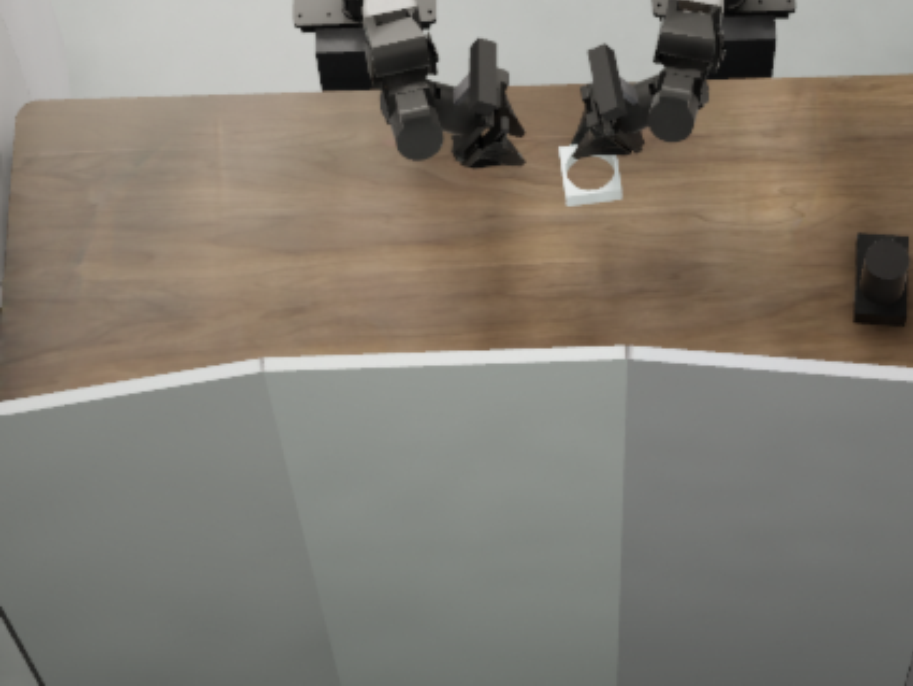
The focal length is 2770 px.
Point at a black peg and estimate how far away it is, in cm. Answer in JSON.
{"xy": [881, 297], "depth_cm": 350.3}
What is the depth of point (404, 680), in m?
3.978
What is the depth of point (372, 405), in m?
3.113
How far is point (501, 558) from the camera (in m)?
3.549
